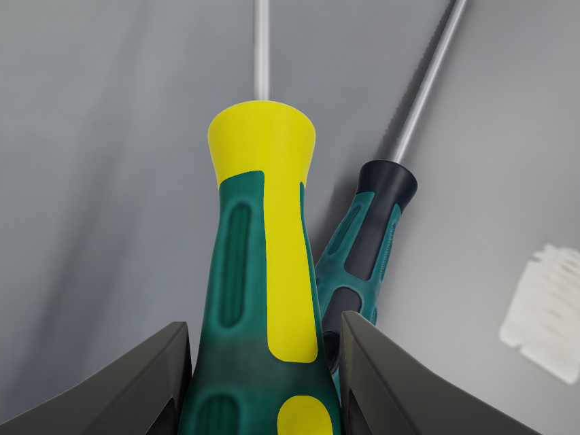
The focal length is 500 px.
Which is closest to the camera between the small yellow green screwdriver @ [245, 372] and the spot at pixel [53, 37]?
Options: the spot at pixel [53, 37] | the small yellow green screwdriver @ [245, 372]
the small yellow green screwdriver @ [245, 372]
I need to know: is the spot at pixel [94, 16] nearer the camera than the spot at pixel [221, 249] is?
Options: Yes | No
No
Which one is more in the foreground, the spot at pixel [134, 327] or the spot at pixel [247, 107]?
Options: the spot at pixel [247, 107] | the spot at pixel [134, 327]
the spot at pixel [247, 107]
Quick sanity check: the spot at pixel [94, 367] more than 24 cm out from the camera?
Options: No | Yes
No
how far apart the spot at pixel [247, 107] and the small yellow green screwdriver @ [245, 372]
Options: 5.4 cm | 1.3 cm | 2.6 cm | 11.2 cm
5.4 cm
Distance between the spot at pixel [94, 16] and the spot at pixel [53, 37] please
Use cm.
2.2 cm
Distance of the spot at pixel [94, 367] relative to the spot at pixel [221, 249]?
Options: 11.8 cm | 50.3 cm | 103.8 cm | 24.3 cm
11.8 cm
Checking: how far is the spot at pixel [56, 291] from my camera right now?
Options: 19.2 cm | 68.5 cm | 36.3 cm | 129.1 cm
19.2 cm
